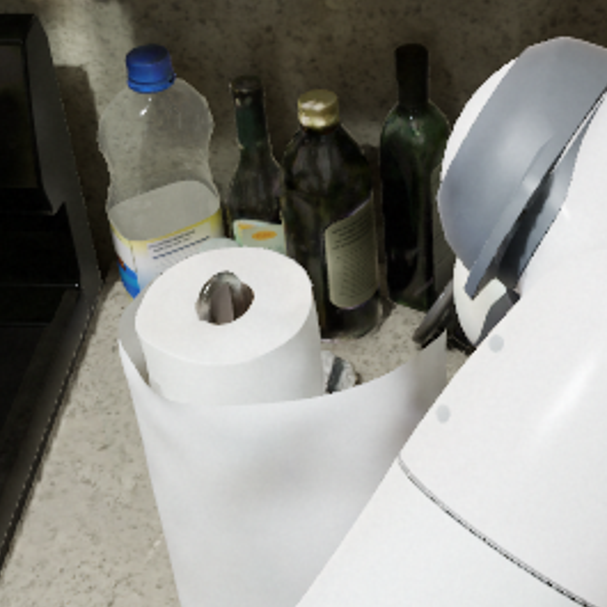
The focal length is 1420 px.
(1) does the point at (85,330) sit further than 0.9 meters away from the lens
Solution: Yes.
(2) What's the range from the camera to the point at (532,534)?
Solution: Depth: 0.44 meters.
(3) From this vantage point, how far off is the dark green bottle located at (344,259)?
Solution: 1.29 meters.
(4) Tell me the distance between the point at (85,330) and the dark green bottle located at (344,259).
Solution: Roughly 0.29 meters in a straight line.
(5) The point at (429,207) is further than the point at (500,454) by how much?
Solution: My estimate is 0.85 meters.
